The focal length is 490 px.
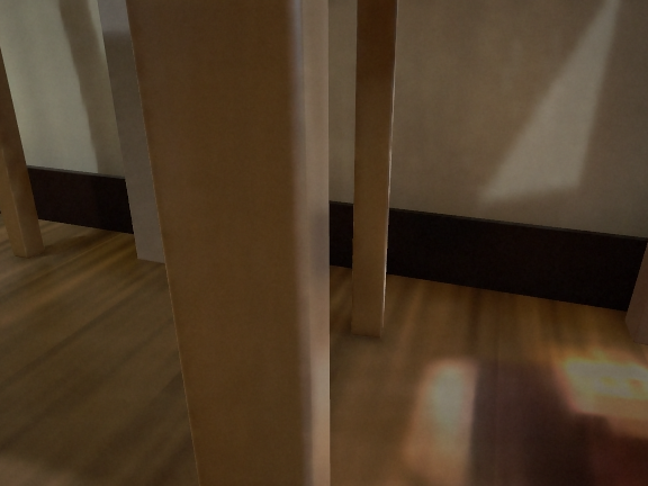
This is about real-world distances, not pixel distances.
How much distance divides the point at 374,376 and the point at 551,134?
1.165 ft

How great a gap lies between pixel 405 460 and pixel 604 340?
0.308m

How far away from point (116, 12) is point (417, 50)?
0.371 meters

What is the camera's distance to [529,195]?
2.012 ft

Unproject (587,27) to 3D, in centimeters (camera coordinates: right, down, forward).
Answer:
(28.8, -23.5, 52.8)

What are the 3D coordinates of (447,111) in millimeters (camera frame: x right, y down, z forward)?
(154, -164, 609)

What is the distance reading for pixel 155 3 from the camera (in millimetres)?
93

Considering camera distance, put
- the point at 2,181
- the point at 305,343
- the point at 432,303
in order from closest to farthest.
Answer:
the point at 305,343
the point at 432,303
the point at 2,181

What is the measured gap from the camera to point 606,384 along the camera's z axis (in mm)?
485

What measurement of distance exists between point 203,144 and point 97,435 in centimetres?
40.8

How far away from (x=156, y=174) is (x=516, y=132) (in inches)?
22.35

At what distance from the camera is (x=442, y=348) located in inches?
21.29

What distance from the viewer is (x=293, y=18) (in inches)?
3.52

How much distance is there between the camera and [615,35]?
1.712 feet

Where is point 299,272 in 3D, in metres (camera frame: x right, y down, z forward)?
(-0.005, 0.007, 0.110)

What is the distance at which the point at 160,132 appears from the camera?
103 mm

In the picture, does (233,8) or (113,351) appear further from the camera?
(113,351)

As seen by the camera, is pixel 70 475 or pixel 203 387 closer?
pixel 203 387

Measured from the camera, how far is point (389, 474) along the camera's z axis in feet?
1.267

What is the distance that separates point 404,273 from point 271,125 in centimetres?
61.7

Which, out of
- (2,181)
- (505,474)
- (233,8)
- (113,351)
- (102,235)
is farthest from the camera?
(102,235)

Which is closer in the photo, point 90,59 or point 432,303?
point 432,303

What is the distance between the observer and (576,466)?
0.392m
